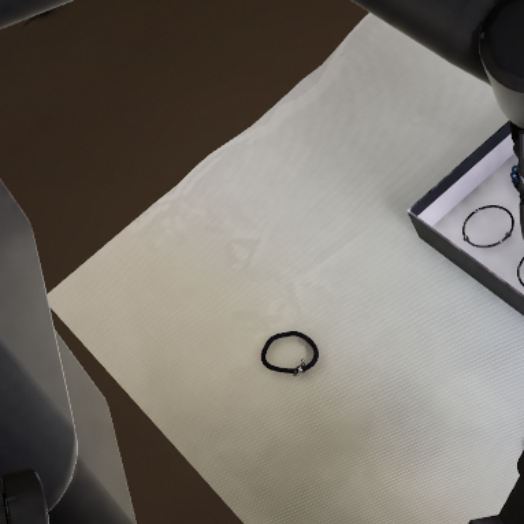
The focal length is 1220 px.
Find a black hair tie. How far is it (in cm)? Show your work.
Position in the image: (298, 334)
Endpoints: (285, 373), (295, 331)
Span in the image = √((295 - 285)² + (373 - 331)²) = 43 px
Physical span ≈ 4.2 cm
Distance from the camera = focal length · physical span / span in the image = 1220 · 4.2 / 43 = 119.2 cm
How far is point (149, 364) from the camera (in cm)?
120.9
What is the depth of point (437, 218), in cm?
119.7
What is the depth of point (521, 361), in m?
1.073
